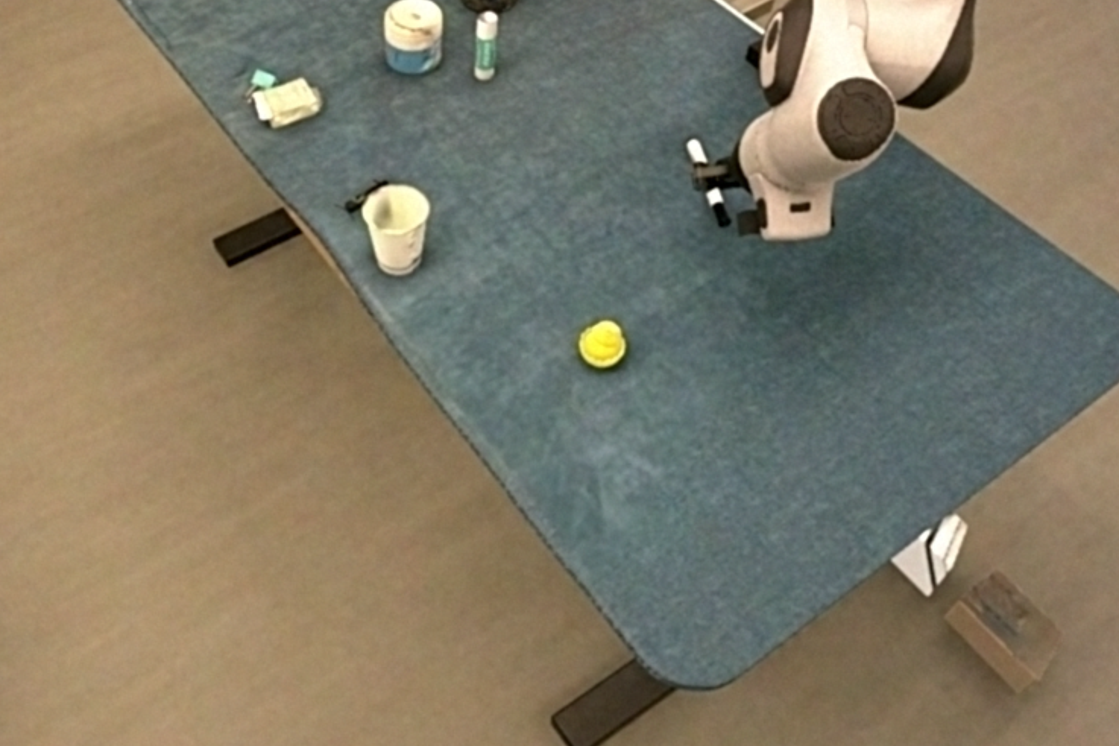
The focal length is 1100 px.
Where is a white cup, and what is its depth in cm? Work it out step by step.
Pixel: (384, 219)
Endpoints: (396, 185), (396, 275)
Apparent size = 275 − 185 = 90 px
Actual size ≈ 10.4 cm
Depth = focal length × actual size ÷ apparent size = 1100 × 10.4 ÷ 90 = 127.1 cm
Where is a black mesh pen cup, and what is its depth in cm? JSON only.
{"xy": [474, 0], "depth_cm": 161.8}
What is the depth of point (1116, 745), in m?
1.65
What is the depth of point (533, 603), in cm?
180.6
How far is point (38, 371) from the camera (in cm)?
212.6
